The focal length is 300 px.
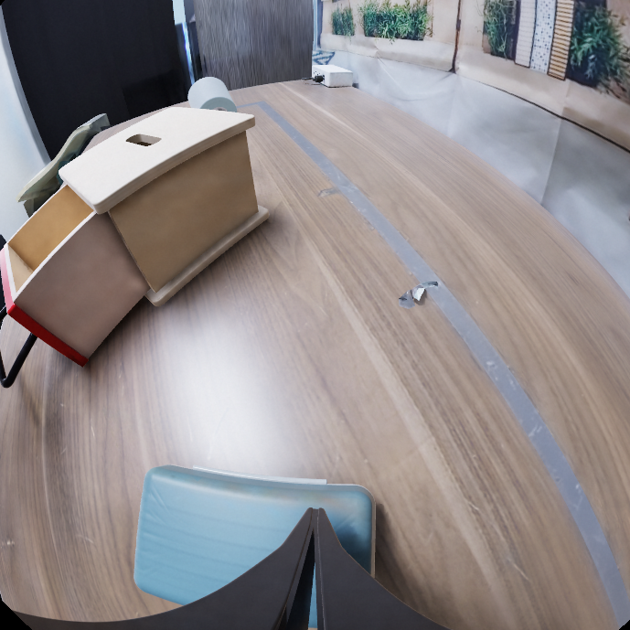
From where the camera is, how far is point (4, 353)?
0.210m

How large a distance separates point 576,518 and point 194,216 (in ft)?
1.260

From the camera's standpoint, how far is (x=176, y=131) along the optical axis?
8.14 inches

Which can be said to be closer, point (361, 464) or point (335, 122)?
point (361, 464)

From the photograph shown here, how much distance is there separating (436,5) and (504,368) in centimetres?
59.8

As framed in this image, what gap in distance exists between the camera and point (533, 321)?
22.2 centimetres

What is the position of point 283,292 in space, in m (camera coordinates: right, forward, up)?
(-0.025, 0.246, 0.019)

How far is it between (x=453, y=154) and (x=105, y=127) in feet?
5.760

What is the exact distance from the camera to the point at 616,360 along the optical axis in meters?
0.190

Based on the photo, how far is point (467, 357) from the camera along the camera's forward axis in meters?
0.206

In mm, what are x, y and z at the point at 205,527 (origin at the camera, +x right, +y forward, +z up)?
(-50, 109, -97)

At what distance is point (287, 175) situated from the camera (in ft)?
1.167

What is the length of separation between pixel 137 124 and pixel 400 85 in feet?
1.760

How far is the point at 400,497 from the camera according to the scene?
0.509 ft

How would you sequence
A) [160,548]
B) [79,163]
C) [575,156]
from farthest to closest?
[575,156], [79,163], [160,548]

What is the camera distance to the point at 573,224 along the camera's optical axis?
0.298 meters

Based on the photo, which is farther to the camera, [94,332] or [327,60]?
[327,60]
